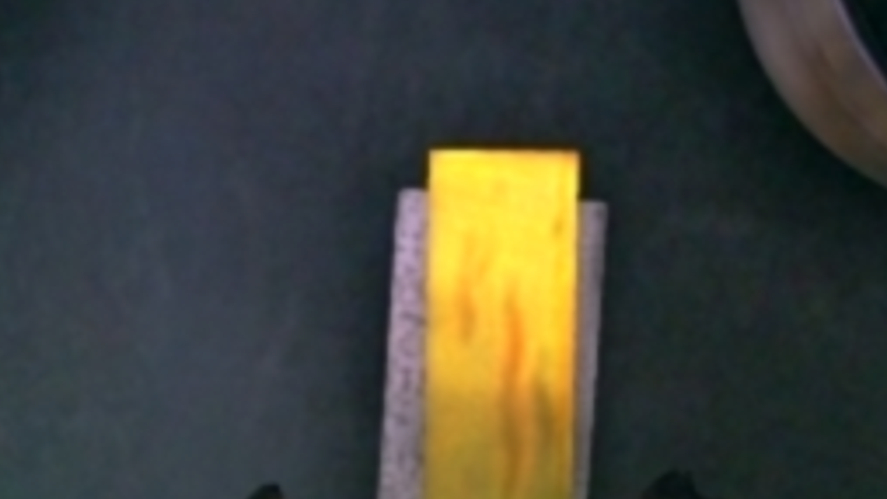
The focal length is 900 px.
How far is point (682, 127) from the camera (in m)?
0.179
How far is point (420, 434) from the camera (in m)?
0.162
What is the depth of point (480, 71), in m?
0.180
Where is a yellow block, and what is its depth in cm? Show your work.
Position in the image: (504, 451)
Endpoints: (426, 365), (572, 368)
Apparent size = sqrt((572 - 426)**2 + (368 - 365)**2) = 146 px
Physical size ~ 2.4 cm
Distance = focal length * physical size / apparent size = 900 * 2.4 / 146 = 14.8 cm
